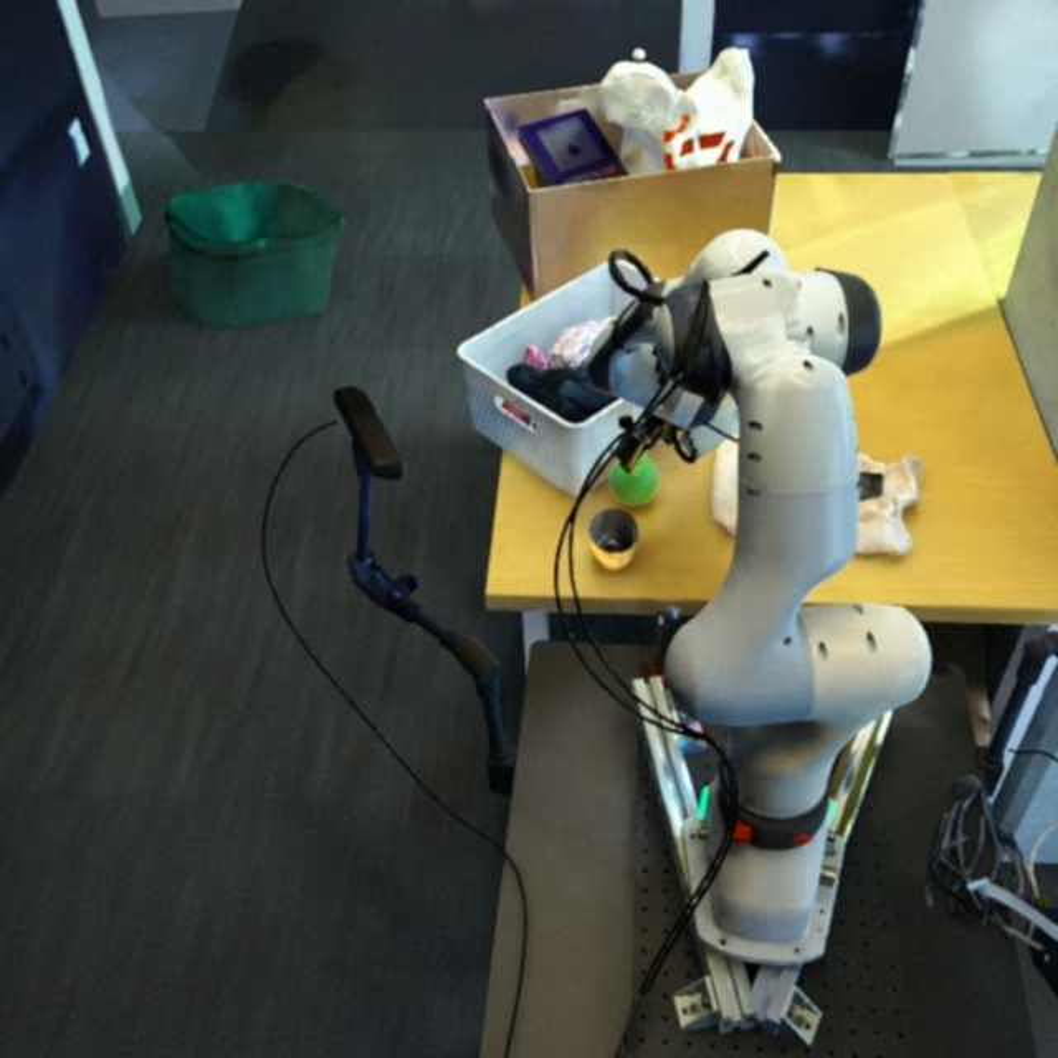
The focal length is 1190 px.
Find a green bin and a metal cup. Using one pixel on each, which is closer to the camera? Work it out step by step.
Green bin: at (263, 248), depth ~ 336.6 cm
Metal cup: at (615, 534), depth ~ 183.7 cm
Compare the depths: 183.7 < 336.6
Closer to the camera: metal cup
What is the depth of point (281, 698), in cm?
256.6
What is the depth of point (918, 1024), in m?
1.308
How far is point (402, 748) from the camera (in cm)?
246.5
